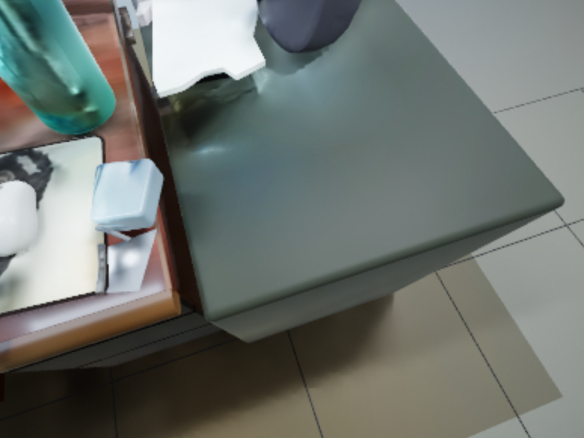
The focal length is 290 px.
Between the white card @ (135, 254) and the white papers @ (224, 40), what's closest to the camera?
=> white card
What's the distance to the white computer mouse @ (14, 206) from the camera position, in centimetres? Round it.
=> 32
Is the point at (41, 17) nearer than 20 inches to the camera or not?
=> Yes
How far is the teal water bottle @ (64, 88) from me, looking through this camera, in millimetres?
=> 345
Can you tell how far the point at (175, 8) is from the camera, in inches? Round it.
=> 21
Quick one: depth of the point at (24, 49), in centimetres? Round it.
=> 30
